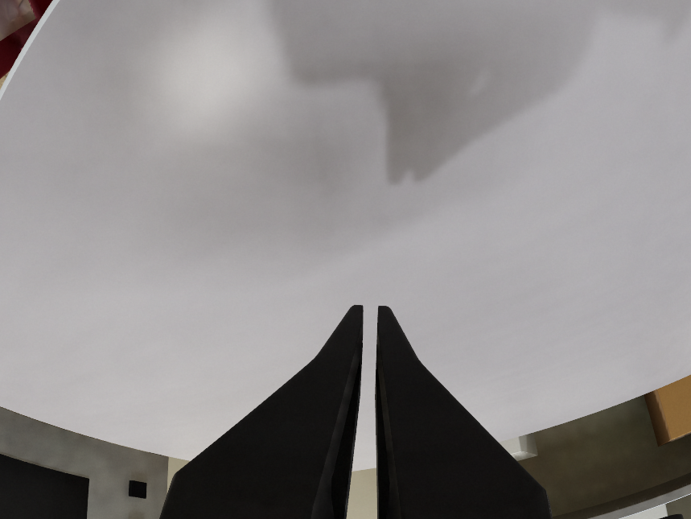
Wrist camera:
From the lens, the point at (266, 327) is about 20.5 centimetres away.
Of the point at (248, 66) and the point at (252, 356), the more remote from the camera is the point at (252, 356).
The depth at the point at (232, 94) is 9.9 centimetres.
The estimated depth of the point at (282, 243) from the camera is 15.1 centimetres.
